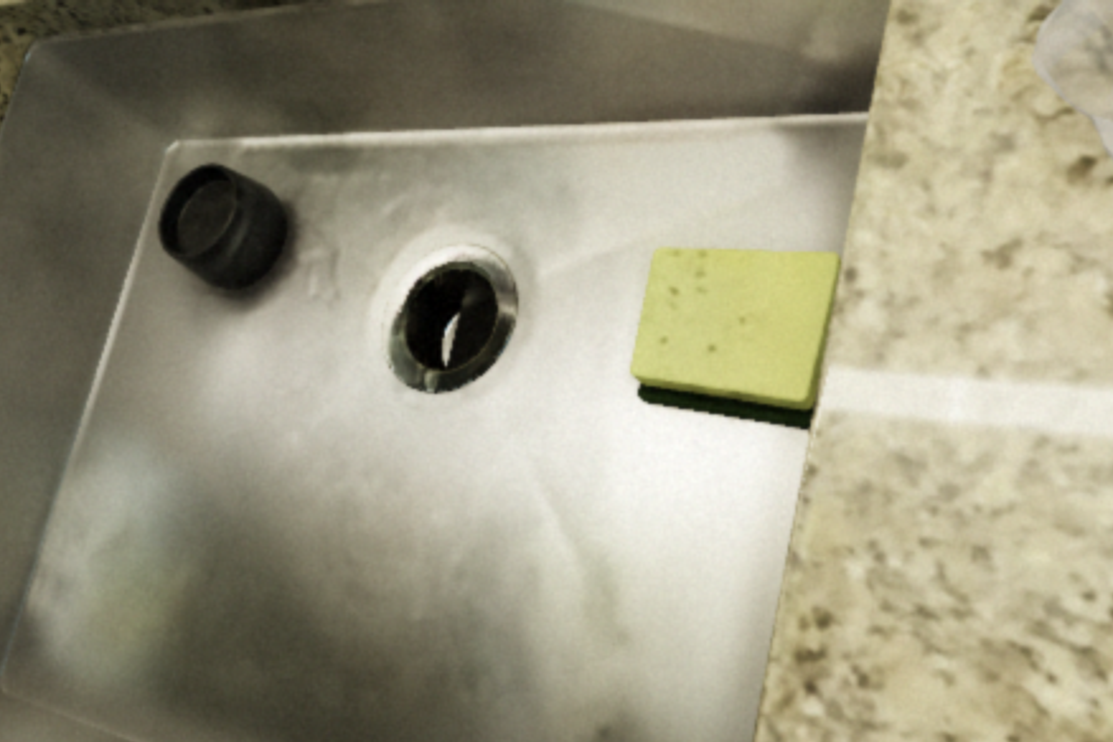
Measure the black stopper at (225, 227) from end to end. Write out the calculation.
Real span ≈ 7.8 cm
Edge pixels: (175, 185), (272, 266)
Span in pixels = sqrt((272 - 175)^2 + (266 - 185)^2) = 126 px
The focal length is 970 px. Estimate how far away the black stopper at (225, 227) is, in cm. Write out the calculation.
Distance = focal length * real span / span in pixels = 970 * 7.8 / 126 = 60.0 cm
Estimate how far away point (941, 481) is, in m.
0.270
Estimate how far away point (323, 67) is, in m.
0.534
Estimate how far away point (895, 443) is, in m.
0.278
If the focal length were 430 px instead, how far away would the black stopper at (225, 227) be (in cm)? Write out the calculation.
Distance = focal length * real span / span in pixels = 430 * 7.8 / 126 = 26.6 cm
